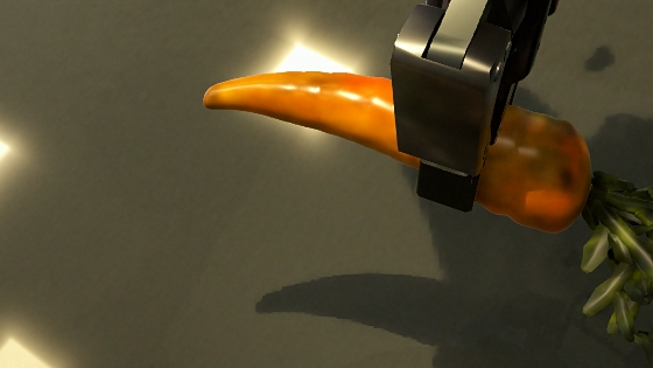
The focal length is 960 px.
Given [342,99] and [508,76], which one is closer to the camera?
[508,76]

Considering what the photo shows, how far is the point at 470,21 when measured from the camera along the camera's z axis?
24.5cm

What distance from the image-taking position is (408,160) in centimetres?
34.1

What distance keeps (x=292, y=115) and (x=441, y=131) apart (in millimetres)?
91

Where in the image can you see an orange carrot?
(526,179)

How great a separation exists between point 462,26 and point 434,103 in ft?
0.074

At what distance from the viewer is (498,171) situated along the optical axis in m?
0.326

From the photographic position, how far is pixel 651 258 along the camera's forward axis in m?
0.319

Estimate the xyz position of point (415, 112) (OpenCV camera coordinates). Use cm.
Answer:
(2.5, -2.0, 26.5)

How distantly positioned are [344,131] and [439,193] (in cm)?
4.1

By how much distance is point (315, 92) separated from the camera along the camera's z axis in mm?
343

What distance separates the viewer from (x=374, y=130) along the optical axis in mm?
339

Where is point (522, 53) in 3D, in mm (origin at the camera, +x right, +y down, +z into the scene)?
(58, -39, 280)

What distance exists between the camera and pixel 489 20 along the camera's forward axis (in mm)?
266

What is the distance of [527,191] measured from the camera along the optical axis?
323 millimetres

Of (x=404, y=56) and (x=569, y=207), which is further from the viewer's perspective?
(x=569, y=207)

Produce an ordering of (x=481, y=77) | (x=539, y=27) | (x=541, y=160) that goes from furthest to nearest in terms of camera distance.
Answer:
(x=541, y=160) → (x=539, y=27) → (x=481, y=77)
